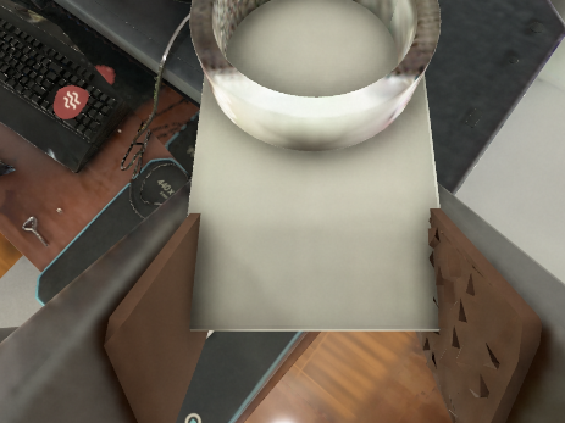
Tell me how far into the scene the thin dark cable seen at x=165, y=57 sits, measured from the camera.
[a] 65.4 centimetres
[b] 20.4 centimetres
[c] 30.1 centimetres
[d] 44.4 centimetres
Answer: [b]
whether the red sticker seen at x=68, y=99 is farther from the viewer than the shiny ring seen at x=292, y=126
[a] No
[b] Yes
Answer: [b]
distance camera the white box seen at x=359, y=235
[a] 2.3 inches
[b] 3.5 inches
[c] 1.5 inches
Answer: [a]
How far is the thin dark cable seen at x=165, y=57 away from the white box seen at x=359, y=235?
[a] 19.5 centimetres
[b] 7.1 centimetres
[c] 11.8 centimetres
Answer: [a]
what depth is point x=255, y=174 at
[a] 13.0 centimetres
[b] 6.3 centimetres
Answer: [b]
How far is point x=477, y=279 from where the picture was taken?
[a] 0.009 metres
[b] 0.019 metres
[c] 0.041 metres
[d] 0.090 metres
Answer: [c]
